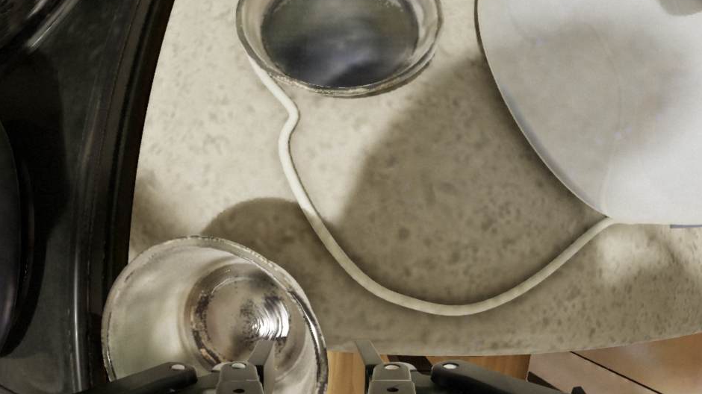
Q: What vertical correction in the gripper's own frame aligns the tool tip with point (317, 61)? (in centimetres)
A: 17 cm up
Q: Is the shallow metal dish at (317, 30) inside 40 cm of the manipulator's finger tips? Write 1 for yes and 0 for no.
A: 1
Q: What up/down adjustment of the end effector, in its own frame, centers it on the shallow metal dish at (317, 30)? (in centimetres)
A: 20 cm up
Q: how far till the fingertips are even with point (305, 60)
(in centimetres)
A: 6 cm
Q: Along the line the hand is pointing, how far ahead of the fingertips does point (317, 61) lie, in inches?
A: 2 in
